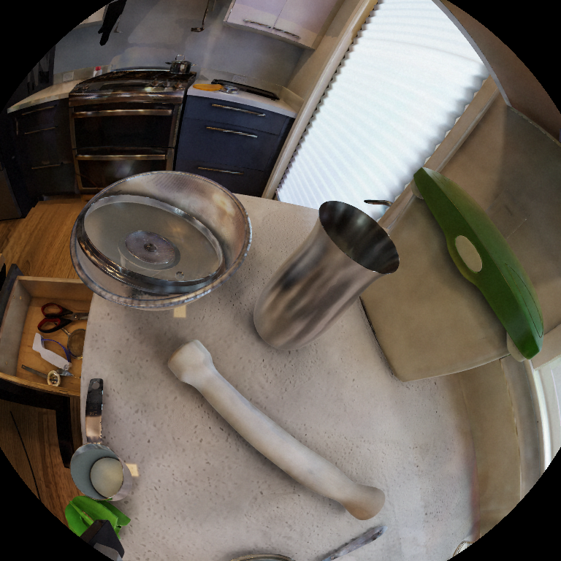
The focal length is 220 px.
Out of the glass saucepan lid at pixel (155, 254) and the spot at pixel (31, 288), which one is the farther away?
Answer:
the spot at pixel (31, 288)
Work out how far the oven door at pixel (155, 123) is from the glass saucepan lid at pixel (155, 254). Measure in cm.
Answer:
129.2 cm
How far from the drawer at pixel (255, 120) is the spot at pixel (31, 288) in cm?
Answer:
141.9 cm
